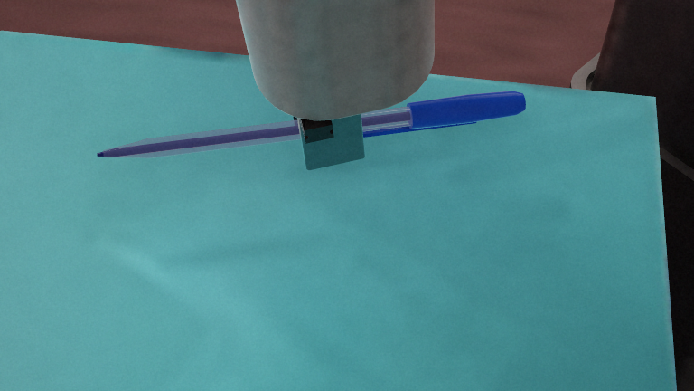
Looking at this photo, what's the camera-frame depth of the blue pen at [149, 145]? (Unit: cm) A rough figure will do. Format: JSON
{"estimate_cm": 47}
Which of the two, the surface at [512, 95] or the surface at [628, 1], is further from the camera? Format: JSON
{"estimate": "surface at [628, 1]"}
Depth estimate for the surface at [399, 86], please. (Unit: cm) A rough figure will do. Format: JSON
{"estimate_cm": 36}
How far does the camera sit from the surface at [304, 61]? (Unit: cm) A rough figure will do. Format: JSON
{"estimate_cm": 34}
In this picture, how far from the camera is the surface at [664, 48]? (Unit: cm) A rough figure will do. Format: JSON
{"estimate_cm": 77}
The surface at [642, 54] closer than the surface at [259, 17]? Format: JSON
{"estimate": false}
